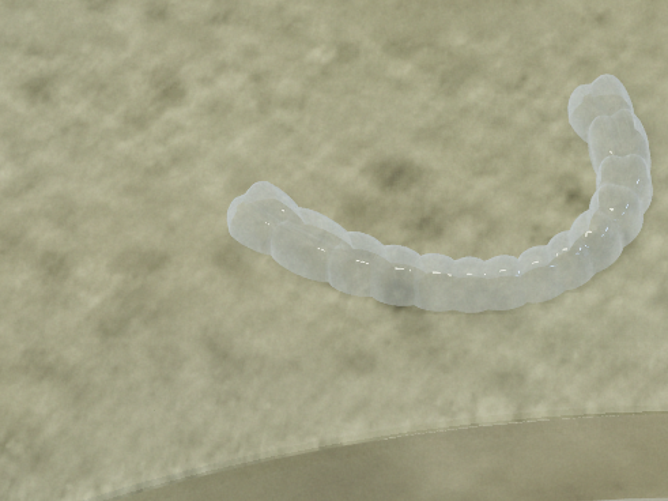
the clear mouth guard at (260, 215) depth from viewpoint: 19.0 in
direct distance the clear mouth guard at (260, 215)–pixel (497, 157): 1.6 in
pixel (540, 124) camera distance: 19.5 in
